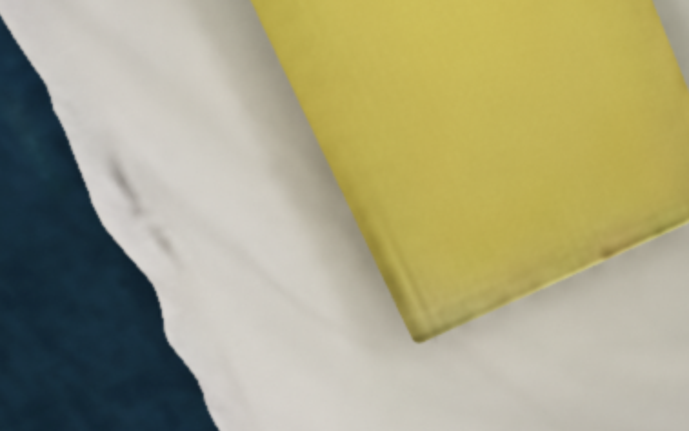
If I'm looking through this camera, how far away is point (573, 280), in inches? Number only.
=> 10.6
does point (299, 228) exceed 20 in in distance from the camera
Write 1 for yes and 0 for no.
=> 0
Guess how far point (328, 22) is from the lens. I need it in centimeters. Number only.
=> 23.5
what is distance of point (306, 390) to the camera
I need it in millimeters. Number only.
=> 277
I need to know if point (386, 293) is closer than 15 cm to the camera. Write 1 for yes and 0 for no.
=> 0
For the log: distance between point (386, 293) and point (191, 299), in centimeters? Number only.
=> 4.3
